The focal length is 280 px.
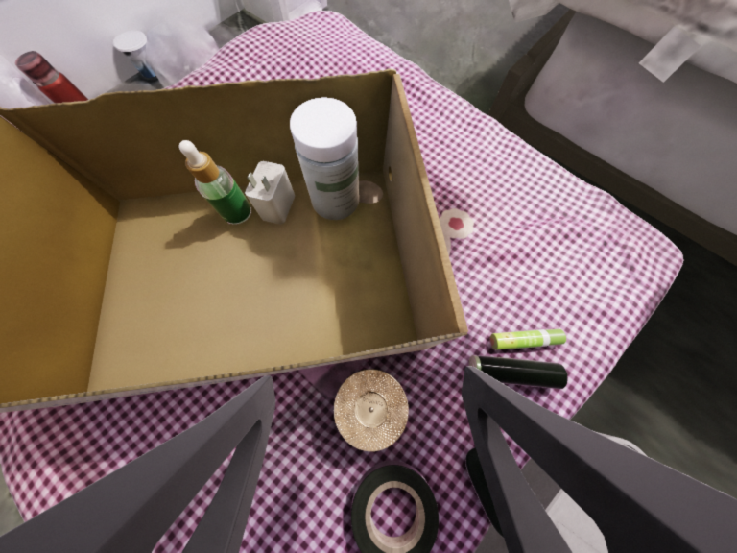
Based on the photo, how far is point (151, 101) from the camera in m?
0.212

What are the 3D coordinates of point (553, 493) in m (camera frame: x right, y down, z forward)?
(0.260, 0.306, 0.395)

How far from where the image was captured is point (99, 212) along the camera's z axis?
0.886 ft

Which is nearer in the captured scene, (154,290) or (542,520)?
(542,520)

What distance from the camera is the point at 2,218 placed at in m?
0.194

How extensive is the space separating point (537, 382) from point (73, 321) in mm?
386

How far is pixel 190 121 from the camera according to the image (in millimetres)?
231

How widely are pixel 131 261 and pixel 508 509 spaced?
0.345 meters

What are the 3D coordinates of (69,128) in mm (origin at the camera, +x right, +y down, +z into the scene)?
(-237, -117, 222)

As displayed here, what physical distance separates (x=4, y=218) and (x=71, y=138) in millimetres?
81

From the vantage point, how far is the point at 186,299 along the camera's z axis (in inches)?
10.37

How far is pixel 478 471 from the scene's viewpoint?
212 mm

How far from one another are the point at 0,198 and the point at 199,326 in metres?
0.155

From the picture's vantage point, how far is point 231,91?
8.44 inches

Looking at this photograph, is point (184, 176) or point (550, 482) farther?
point (550, 482)

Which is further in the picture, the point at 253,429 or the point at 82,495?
the point at 253,429

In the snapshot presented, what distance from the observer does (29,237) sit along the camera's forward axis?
0.684 feet
